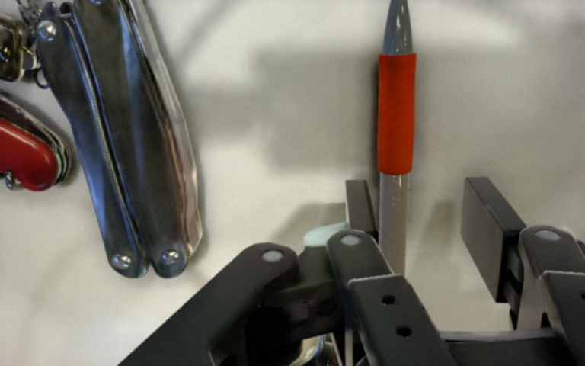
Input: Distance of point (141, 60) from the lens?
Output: 15.1 cm
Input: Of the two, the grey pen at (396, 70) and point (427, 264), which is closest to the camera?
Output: the grey pen at (396, 70)
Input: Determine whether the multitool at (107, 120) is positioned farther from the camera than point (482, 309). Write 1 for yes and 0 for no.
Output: 0
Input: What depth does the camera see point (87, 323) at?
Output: 21.1 cm
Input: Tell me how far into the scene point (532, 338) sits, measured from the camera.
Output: 9.3 cm
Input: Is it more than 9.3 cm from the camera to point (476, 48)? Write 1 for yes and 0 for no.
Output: 1
